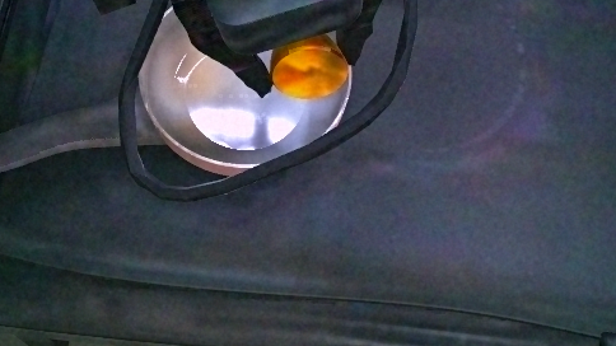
the spot at pixel x=392, y=328 camera distance (inches):
16.2
measured depth of the spot at pixel x=307, y=96 (inches):
15.8
depth of the spot at pixel x=196, y=255 (inches):
16.5
the spot at pixel x=307, y=96 / the spot at pixel x=88, y=317 distance (inches):
6.2
depth at the spot at pixel x=443, y=331 (inches):
16.3
3D dist the spot at pixel x=196, y=255 to the spot at pixel x=455, y=233 (inches):
5.5
